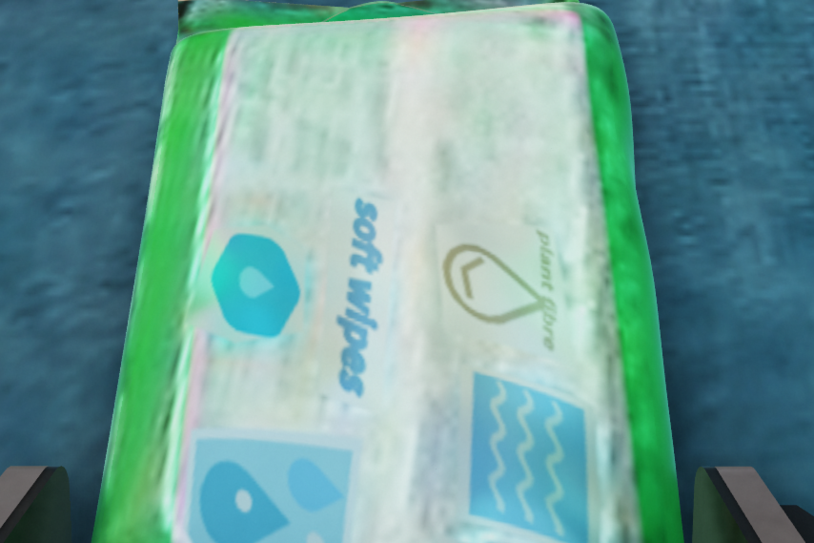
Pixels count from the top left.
To grasp the spot at (296,44), the jaws have to slide left.
In the plane at right angles to the fingers, the tool must move to align with the spot at (365,116) by 0.003 m to the left and 0.054 m up.
To aim the arm at the spot at (368,208), jog it 0.002 m to the left and 0.043 m up.
Measured along the approach axis, the fingertips are short of the spot at (368,208) by 0.005 m.
Along the tool axis, the spot at (296,44) sits beyond the tool tip by 0.026 m.
